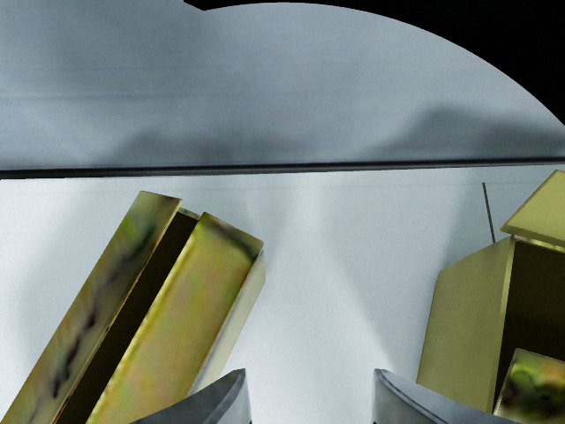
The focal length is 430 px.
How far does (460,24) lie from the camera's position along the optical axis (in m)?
0.015

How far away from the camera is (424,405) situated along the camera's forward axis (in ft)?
0.221

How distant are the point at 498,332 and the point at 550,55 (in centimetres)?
22.6

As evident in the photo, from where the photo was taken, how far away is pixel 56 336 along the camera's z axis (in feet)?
0.697

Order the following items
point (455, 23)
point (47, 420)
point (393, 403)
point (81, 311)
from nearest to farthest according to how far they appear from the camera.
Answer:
point (455, 23), point (393, 403), point (47, 420), point (81, 311)

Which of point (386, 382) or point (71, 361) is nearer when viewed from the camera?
point (386, 382)

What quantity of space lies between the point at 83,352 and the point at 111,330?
0.072 ft

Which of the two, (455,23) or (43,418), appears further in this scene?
(43,418)

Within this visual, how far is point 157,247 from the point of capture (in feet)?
0.756

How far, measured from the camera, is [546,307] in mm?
214

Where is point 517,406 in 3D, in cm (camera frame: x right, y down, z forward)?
(10.4, 8.6, 18.9)

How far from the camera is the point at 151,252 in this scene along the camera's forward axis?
20.8cm

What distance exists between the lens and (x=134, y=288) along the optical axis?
0.224 meters

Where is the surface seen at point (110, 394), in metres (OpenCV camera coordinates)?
(-0.079, 0.084, 0.196)

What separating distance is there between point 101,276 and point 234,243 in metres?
0.070

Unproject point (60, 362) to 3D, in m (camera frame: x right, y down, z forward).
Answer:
(-0.105, 0.071, 0.202)

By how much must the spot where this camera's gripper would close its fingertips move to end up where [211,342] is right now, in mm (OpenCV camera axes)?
(-41, 23, 116)

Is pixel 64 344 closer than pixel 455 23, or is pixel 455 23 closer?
pixel 455 23

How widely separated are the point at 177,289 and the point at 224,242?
0.110 ft

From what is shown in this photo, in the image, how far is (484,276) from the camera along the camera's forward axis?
24.2 centimetres

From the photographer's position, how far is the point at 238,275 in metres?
0.223

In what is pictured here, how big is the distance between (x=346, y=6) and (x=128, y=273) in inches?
8.28

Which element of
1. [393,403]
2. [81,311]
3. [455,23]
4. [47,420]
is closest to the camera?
[455,23]

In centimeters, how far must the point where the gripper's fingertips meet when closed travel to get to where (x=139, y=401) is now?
13.3

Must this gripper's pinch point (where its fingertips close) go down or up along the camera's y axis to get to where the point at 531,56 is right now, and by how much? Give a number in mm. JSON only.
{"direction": "up", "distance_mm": 48}

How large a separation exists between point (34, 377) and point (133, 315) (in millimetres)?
52

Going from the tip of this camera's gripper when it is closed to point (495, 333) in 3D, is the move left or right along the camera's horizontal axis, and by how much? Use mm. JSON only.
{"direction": "right", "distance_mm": 100}
